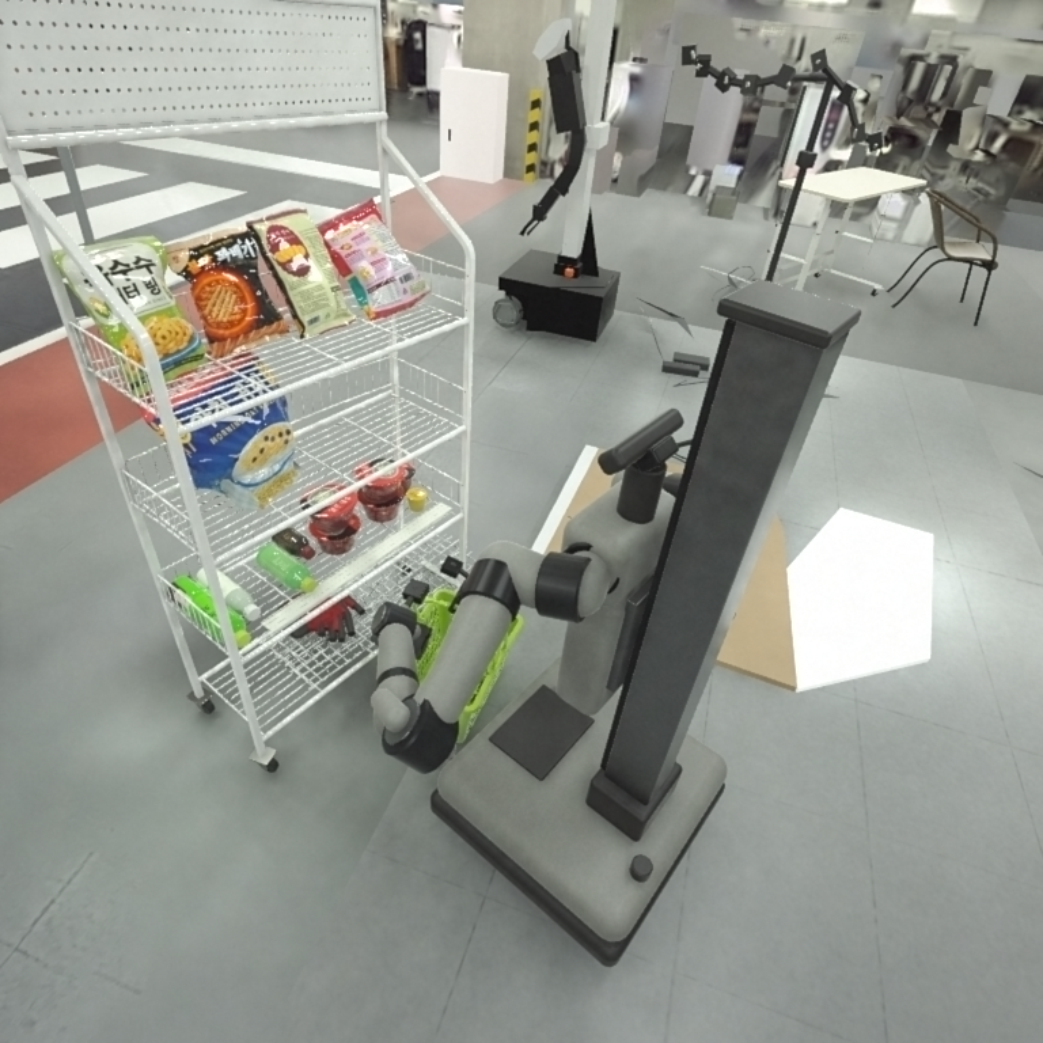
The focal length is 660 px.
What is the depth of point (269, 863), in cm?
140.3
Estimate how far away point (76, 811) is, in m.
1.45
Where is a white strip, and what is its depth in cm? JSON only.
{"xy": [329, 588], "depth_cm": 151.0}
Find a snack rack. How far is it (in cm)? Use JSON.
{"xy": [219, 118], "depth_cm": 110.8}
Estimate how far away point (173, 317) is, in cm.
110.8
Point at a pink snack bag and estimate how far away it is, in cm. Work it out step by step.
Position in the image: (397, 279)
Edge pixels: (345, 278), (399, 244)
Span in pixels = sqrt((399 - 345)^2 + (278 - 244)^2) = 64 px
Real span: about 13.6 cm
Depth = focal length * real span / span in pixels = 660 * 13.6 / 64 = 140.2 cm
